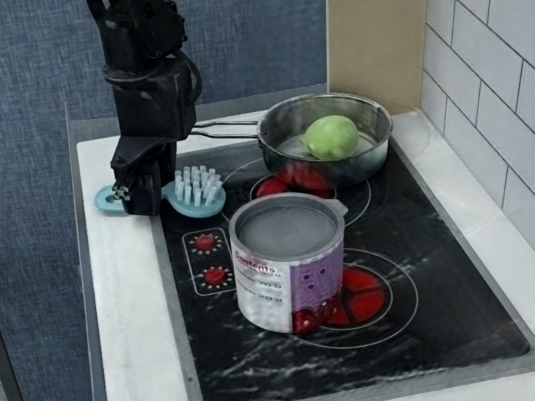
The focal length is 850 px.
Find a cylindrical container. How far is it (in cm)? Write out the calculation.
Pixel: (257, 282)
Endpoints: (236, 285), (342, 281)
Size in the image = √((342 - 236)² + (285 - 281)²) = 106 px
True size ≈ 6.1 cm
Depth = focal length × true size / size in the image = 850 × 6.1 / 106 = 48.9 cm
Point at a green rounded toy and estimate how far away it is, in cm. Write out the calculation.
Pixel: (343, 135)
Endpoints: (315, 156), (351, 120)
Size in the image = √((351 - 315)² + (156 - 120)²) = 51 px
True size ≈ 3.6 cm
Depth = focal length × true size / size in the image = 850 × 3.6 / 51 = 60.0 cm
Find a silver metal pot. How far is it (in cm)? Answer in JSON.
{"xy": [288, 163], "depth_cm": 59.9}
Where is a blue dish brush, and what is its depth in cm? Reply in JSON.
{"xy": [187, 191], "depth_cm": 58.2}
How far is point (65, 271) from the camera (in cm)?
88.3
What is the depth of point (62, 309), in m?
0.913
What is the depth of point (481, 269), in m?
0.520
